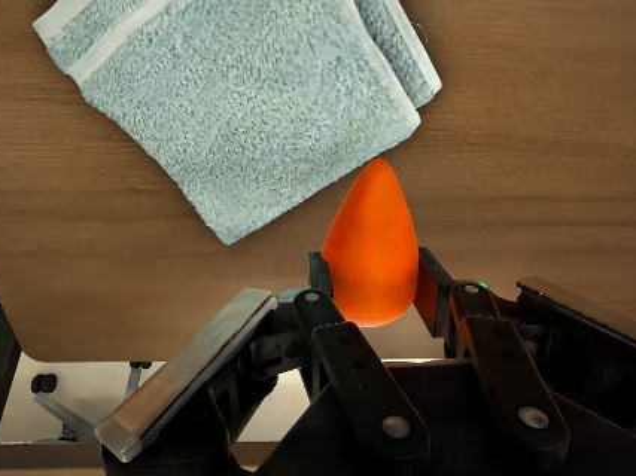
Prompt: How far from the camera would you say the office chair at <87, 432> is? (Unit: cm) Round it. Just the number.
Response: 126

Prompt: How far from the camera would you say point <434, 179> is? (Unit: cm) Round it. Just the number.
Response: 29

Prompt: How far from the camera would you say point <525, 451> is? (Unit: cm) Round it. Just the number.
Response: 7

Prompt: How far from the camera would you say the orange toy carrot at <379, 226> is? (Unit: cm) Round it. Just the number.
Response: 14

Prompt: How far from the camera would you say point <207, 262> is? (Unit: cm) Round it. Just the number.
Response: 31

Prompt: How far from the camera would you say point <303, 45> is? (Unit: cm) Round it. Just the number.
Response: 22

